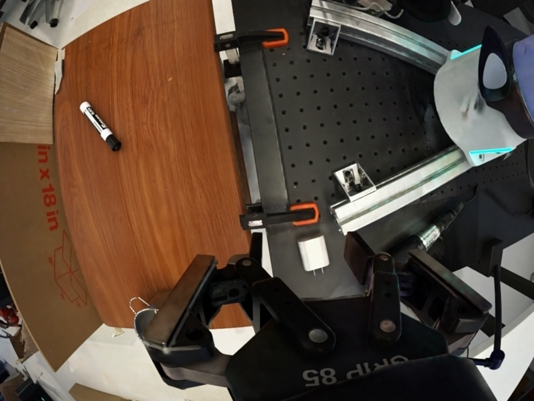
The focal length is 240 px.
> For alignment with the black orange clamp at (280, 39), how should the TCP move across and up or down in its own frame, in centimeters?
Correction is 0.4 cm to the left and 21.6 cm up.
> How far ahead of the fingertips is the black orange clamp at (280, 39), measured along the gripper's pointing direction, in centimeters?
About 20.0 cm.
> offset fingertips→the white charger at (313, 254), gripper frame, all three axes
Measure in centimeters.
4.2 cm to the right, 9.5 cm down and 14.0 cm forward from the fingertips.
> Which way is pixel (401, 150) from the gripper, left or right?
Right.
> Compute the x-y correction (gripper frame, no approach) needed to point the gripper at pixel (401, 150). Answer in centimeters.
The in-plane displacement from the gripper axis to pixel (401, 150) amounts to 18.9 cm to the right and 5.6 cm up.
